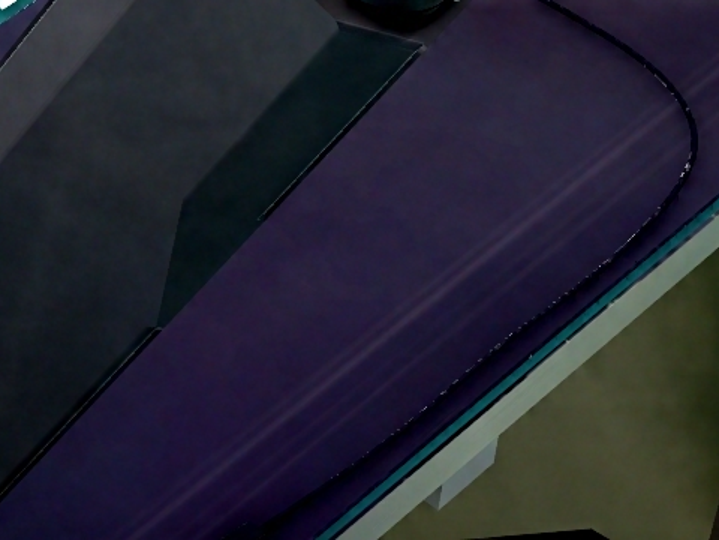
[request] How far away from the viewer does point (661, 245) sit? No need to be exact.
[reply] It's 4 feet away.
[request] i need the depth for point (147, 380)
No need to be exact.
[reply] 4 feet from the camera.
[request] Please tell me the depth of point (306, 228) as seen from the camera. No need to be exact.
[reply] Its depth is about 4 feet.
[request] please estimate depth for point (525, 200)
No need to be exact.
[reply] 4 feet from the camera.
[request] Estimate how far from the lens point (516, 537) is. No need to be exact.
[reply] About 6 feet from the camera.
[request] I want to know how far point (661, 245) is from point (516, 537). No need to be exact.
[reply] ~2 feet
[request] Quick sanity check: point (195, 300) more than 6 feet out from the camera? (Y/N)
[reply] N
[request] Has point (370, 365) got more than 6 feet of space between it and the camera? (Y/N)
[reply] N
